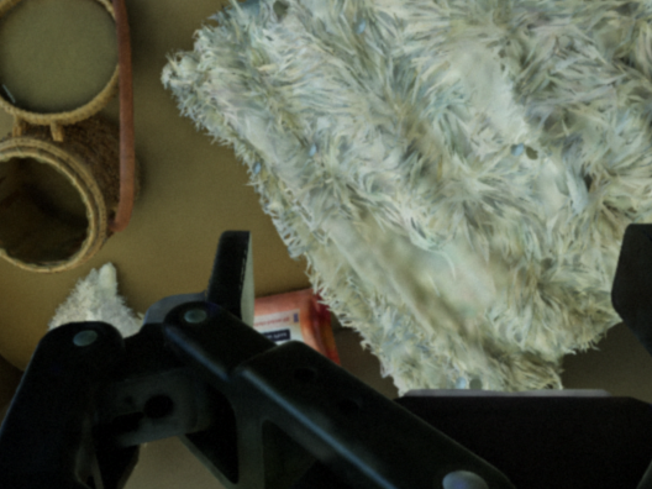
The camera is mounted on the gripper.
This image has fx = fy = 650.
Estimate the distance from the camera to the round wicker bag near [63, 72]. Measure in centimeters. Number only. -> 55.8
How far away from the viewer does the spot at pixel [204, 205] sit? Measure in centimeters. Number only. -> 67.4
Determine whether the spot at pixel [604, 413] or the spot at pixel [68, 130] is closer to the camera. -> spot at pixel [604, 413]
Guess how far the spot at pixel [532, 42] is from the lens. Measure in centimeters. Number only. -> 45.0
